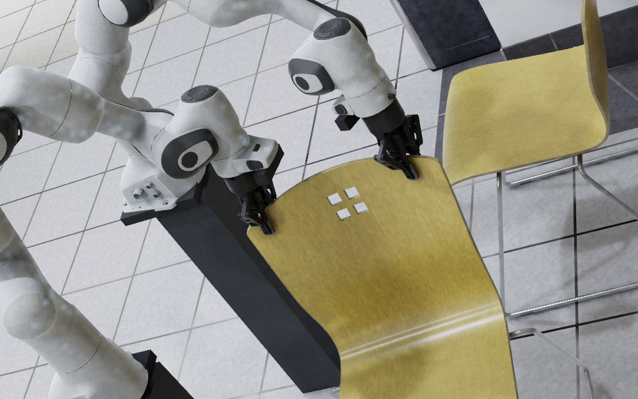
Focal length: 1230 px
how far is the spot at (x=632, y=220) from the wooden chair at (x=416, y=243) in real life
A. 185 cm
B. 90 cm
B.

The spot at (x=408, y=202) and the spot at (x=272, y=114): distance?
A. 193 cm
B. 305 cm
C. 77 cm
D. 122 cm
A.

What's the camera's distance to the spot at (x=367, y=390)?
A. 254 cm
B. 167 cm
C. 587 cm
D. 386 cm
A.

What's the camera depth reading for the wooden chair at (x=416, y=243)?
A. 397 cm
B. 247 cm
B.

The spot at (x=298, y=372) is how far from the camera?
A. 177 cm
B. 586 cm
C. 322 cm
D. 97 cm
C.

